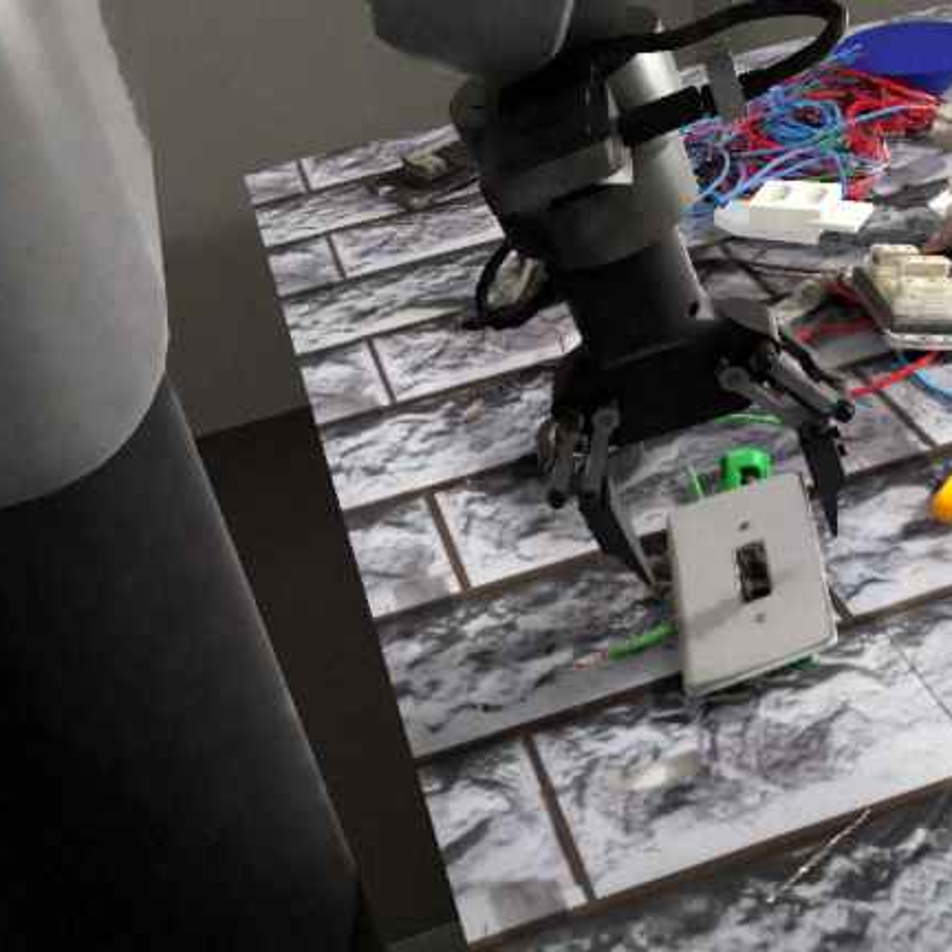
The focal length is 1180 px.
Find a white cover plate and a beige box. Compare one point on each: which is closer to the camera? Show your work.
White cover plate: at (732, 648), depth ≈ 50.2 cm
Beige box: at (948, 120), depth ≈ 87.4 cm
Comparison: 50.2 < 87.4
Closer: white cover plate
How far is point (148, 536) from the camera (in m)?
0.322
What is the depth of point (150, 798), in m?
0.350
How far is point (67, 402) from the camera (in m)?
0.228
